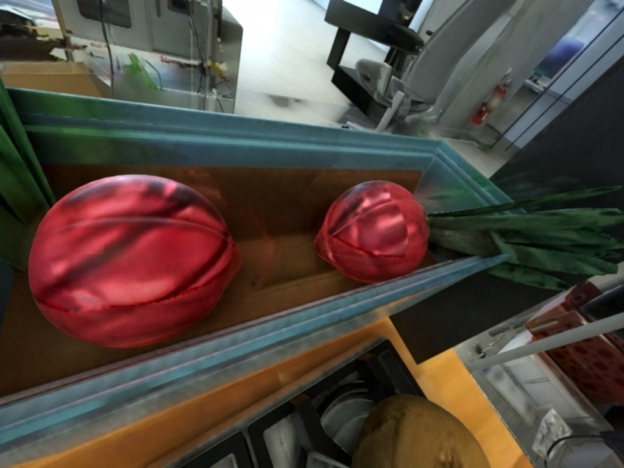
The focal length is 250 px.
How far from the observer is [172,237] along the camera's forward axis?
6.4 cm

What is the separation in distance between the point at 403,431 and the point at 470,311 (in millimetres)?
113

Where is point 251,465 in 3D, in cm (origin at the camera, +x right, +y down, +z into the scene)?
(-3.6, 13.6, 14.5)

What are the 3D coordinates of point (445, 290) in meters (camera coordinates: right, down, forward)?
(0.117, 0.050, 0.216)

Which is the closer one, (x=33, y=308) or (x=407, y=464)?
(x=33, y=308)

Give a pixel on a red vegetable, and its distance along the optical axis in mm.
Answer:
[114, 250], 57 mm

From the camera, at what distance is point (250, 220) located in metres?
0.139

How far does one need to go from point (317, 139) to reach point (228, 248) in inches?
3.34

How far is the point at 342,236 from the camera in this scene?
11.3 cm

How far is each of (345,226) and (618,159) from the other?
14.8 centimetres

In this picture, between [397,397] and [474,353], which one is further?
[474,353]

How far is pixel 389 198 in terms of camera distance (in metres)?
0.113

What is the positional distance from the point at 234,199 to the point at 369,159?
3.50 inches

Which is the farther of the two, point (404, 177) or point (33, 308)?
point (404, 177)

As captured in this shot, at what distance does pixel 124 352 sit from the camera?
9.2 cm

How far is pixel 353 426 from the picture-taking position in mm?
181

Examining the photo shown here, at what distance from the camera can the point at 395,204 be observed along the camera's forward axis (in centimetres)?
10.9

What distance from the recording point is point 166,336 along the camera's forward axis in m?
0.072
